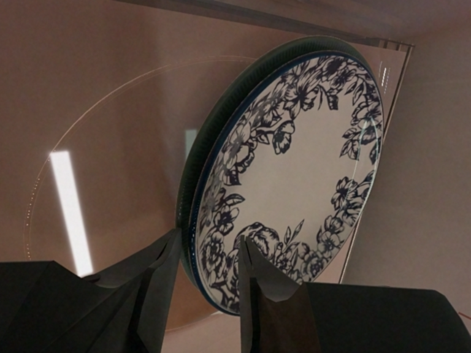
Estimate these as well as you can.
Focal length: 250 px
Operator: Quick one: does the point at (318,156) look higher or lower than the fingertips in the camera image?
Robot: higher
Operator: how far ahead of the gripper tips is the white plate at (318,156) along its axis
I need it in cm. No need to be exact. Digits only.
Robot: 9
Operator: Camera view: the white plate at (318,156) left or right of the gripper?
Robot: right
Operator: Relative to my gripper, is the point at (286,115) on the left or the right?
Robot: right
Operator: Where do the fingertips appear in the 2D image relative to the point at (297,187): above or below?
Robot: below
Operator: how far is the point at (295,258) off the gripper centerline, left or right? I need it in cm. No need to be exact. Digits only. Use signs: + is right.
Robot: +7
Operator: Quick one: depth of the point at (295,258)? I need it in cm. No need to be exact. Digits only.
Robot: 25
